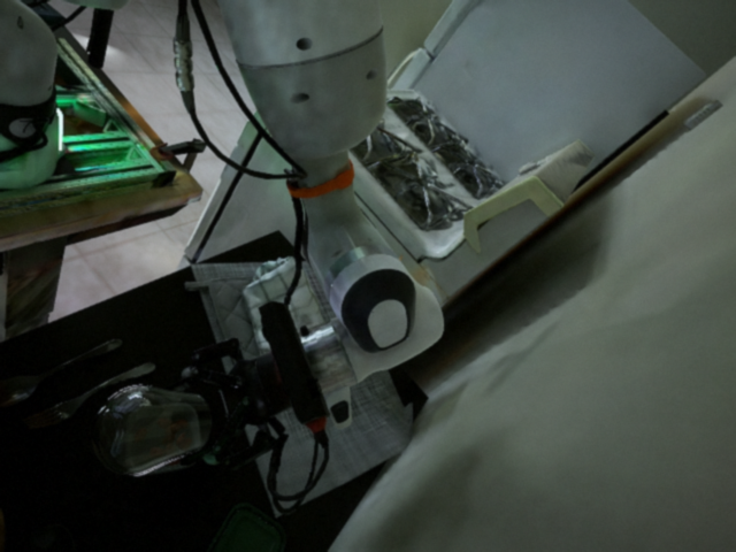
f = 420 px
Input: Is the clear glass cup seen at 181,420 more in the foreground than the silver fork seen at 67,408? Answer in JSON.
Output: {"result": true}
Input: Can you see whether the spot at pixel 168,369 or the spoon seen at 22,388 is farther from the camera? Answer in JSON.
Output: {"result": "spot at pixel 168,369"}
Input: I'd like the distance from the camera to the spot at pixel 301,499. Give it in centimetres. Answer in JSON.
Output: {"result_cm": 46.7}
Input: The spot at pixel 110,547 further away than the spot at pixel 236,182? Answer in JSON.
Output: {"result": false}
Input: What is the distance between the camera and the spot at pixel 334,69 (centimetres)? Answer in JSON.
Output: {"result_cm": 27.8}
